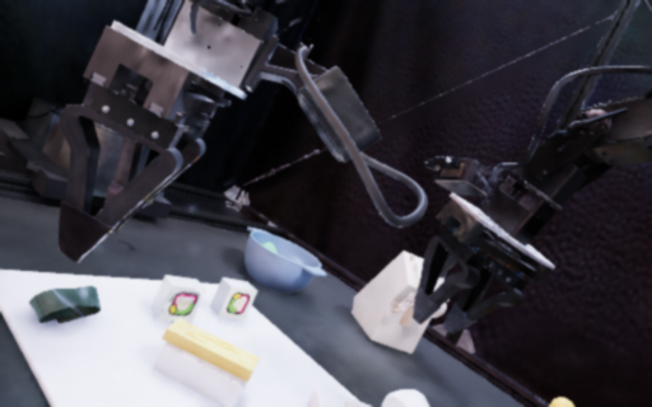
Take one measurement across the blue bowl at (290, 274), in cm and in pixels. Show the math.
True span ≈ 10.9 cm
Opposite edges: (245, 247), (311, 280)
Span in the image = √((311 − 245)² + (280 − 247)²) = 74 px
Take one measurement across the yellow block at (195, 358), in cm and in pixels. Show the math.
True span ≈ 7.0 cm
Opposite edges: (165, 343), (246, 384)
Span in the image = √((246 − 165)² + (384 − 343)²) = 91 px
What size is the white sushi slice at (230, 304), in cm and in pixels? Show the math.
True span ≈ 4.2 cm
Opposite edges: (225, 317), (241, 281)
Span in the image = √((241 − 225)² + (317 − 281)²) = 39 px
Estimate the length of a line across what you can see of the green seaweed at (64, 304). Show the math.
True span ≈ 2.6 cm
Opposite edges: (63, 288), (66, 321)
Span in the image = √((66 − 63)² + (321 − 288)²) = 33 px
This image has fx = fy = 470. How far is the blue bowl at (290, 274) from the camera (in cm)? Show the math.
Depth = focal length × true span / span in the image = 470 × 10.9 / 74 = 69.2 cm
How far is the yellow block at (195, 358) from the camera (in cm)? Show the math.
Depth = focal length × true span / span in the image = 470 × 7.0 / 91 = 36.2 cm
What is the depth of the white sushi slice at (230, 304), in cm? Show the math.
Depth = focal length × true span / span in the image = 470 × 4.2 / 39 = 50.6 cm
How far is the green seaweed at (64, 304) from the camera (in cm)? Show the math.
Depth = focal length × true span / span in the image = 470 × 2.6 / 33 = 37.0 cm
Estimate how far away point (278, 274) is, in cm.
66.0
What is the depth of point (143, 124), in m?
0.211
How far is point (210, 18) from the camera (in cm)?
24.2
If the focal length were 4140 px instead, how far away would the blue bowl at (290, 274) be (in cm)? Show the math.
Depth = focal length × true span / span in the image = 4140 × 10.9 / 74 = 609.8 cm
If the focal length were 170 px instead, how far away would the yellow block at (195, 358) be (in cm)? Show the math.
Depth = focal length × true span / span in the image = 170 × 7.0 / 91 = 13.1 cm
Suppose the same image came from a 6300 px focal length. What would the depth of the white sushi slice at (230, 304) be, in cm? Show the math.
Depth = focal length × true span / span in the image = 6300 × 4.2 / 39 = 678.5 cm
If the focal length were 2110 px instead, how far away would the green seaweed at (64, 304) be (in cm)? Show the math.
Depth = focal length × true span / span in the image = 2110 × 2.6 / 33 = 166.2 cm
